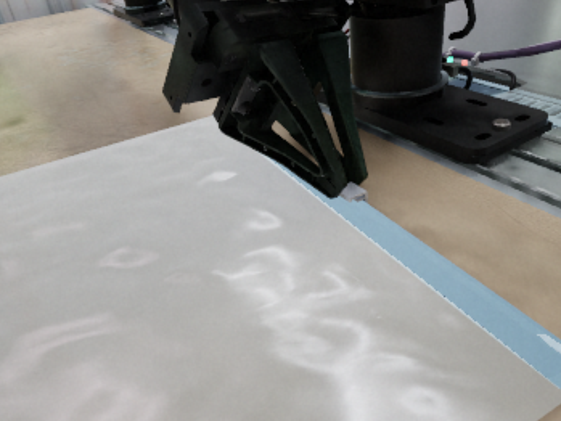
* **pixel 481,150 vs pixel 429,108 farther:** pixel 429,108
* **extra camera distance pixel 16,24 compared to pixel 553,161:** 63cm
* **sensor-to-pixel 380,167 distance:** 27cm
* **distance camera to pixel 388,204:** 24cm
